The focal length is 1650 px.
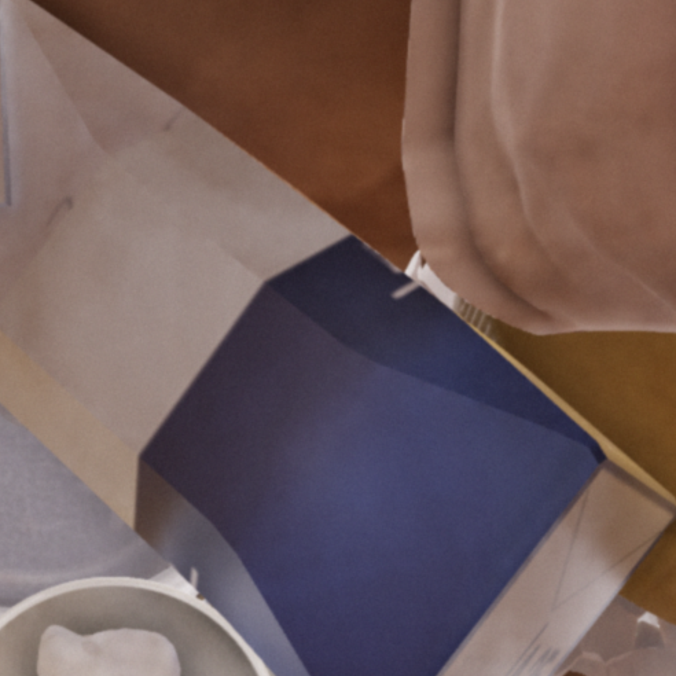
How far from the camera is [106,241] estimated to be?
191 mm

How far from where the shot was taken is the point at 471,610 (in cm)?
16.8

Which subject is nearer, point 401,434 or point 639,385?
point 401,434

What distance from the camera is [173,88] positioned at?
24.0 cm

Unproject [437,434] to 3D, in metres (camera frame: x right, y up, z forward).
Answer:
(0.010, -0.010, 0.171)

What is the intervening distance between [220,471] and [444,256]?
0.047 m

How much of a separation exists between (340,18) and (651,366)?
64 mm

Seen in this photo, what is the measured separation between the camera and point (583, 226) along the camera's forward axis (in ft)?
0.400

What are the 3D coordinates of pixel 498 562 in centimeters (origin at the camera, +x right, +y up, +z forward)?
(1.6, -2.3, 16.8)

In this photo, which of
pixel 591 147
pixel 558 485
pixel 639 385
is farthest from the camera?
pixel 639 385

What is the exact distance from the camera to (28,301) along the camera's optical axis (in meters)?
0.193

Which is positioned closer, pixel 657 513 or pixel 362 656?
pixel 362 656

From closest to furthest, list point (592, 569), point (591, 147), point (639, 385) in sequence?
point (591, 147) < point (592, 569) < point (639, 385)

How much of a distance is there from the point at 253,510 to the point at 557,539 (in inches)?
1.27

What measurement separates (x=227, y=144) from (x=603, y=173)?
0.088 meters

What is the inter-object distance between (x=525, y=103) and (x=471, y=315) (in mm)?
100

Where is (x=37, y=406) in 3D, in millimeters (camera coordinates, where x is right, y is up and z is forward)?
(-36, -8, 196)

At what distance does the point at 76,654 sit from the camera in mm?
169

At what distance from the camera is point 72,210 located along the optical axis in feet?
0.634

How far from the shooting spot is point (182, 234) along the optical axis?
0.612 ft

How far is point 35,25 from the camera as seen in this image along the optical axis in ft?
0.672

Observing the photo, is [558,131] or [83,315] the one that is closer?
[558,131]

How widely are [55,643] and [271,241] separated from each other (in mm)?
50
